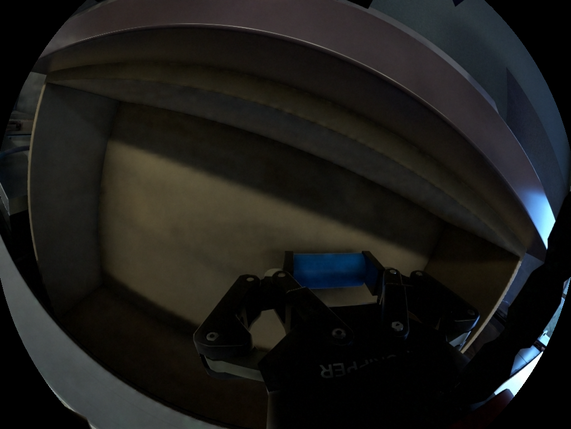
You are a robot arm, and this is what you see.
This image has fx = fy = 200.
depth from camera for pixel column 370, row 215
(in cm)
roughly 17.1 centimeters
depth from camera for pixel column 178, row 265
(in cm)
roughly 18.7 centimeters
depth from camera for pixel column 346, row 204
(in cm)
roughly 16.9 centimeters
